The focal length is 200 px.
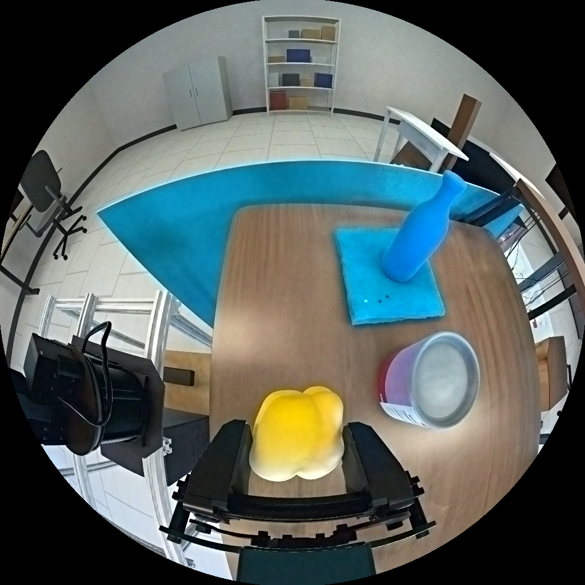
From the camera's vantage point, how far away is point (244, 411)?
0.136 m

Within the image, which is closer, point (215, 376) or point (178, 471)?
point (215, 376)

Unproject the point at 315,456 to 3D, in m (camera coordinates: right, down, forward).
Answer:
(0.010, 0.072, 0.068)

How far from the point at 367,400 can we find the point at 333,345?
0.055m

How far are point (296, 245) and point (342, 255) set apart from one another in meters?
0.049

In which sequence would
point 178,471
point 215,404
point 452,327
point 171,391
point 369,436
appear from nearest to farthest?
point 369,436 < point 215,404 < point 452,327 < point 178,471 < point 171,391

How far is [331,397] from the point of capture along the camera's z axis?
0.293 ft

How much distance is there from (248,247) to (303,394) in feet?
0.515

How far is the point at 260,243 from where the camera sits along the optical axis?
20.7cm

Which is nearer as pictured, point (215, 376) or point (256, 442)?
point (256, 442)

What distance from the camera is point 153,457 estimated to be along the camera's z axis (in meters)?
0.133

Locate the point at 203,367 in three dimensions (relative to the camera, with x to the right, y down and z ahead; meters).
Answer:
(-0.324, 0.274, 0.657)

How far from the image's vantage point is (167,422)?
1.213 feet

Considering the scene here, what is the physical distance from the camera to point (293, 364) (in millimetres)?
154

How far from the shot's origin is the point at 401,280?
0.552 feet

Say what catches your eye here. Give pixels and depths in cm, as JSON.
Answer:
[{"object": "blue bottle", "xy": [419, 239], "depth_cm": 12.2}, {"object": "yellow bell pepper", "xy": [280, 454], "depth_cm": 6.6}, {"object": "can", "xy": [419, 370], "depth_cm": 10.4}]

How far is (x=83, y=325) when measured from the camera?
199 mm

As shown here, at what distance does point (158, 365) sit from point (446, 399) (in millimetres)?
282
